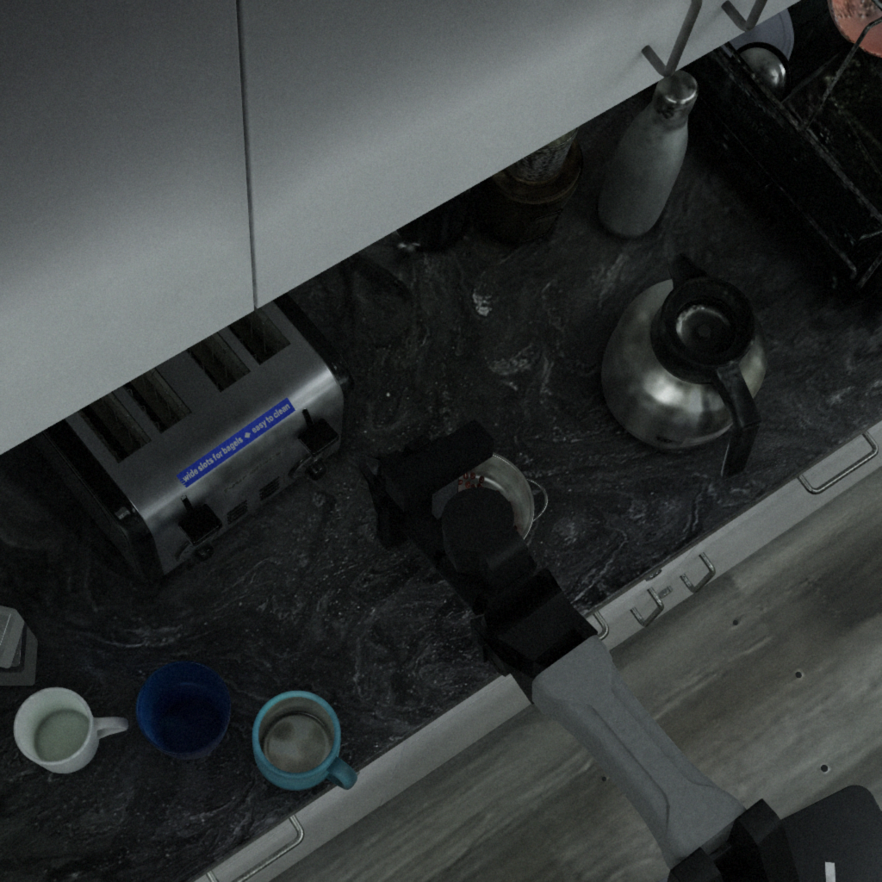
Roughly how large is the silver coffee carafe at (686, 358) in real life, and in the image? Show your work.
Real size ~ 15.8 cm
Edges: (616, 325), (757, 392)
Apparent size = sqrt((757 - 616)**2 + (392 - 325)**2) = 156 px
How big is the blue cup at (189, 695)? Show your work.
Real size ~ 8.7 cm
Edges: (162, 751), (205, 665)
Apparent size = sqrt((205 - 162)**2 + (751 - 665)**2) = 96 px
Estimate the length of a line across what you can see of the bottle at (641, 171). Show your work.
Real size ~ 6.8 cm
Edges: (613, 160), (673, 184)
Apparent size = sqrt((673 - 613)**2 + (184 - 160)**2) = 65 px
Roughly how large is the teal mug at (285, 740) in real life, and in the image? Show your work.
Real size ~ 8.2 cm
Edges: (252, 741), (340, 739)
Apparent size = sqrt((340 - 252)**2 + (741 - 739)**2) = 88 px
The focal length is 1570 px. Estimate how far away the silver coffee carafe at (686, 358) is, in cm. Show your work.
Depth = focal length * real size / apparent size = 1570 * 15.8 / 156 = 159.0 cm
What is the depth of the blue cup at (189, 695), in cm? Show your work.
Depth = focal length * real size / apparent size = 1570 * 8.7 / 96 = 142.3 cm
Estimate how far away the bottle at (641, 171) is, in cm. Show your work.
Depth = focal length * real size / apparent size = 1570 * 6.8 / 65 = 164.2 cm
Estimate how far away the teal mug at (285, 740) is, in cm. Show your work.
Depth = focal length * real size / apparent size = 1570 * 8.2 / 88 = 146.3 cm
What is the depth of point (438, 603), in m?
1.60
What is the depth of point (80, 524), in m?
1.59
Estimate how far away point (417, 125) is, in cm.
109.2
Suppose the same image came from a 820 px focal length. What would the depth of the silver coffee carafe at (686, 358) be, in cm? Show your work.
Depth = focal length * real size / apparent size = 820 * 15.8 / 156 = 83.1 cm
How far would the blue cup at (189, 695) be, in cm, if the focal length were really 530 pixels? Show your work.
Depth = focal length * real size / apparent size = 530 * 8.7 / 96 = 48.0 cm
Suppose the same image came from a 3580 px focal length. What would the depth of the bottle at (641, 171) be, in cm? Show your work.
Depth = focal length * real size / apparent size = 3580 * 6.8 / 65 = 374.5 cm
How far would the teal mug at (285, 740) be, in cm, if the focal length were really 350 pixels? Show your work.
Depth = focal length * real size / apparent size = 350 * 8.2 / 88 = 32.6 cm
